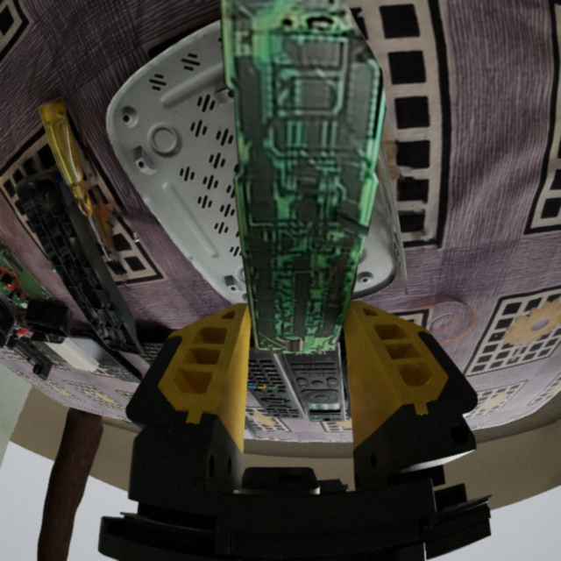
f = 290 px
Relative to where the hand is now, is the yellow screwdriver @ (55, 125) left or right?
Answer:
Left.
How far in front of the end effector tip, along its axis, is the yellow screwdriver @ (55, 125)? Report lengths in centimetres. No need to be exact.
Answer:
Roughly 5 cm.
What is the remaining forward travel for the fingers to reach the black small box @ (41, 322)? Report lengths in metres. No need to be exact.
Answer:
Roughly 0.06 m.
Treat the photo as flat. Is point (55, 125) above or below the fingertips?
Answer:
Above.
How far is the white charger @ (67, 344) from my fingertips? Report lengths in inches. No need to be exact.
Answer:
Roughly 12 in.
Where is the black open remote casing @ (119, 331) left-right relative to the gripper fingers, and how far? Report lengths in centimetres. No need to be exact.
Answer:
Left 16 cm.
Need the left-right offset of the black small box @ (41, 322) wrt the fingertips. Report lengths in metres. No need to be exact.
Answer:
Left 0.27 m.
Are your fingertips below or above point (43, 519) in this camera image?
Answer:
Above.
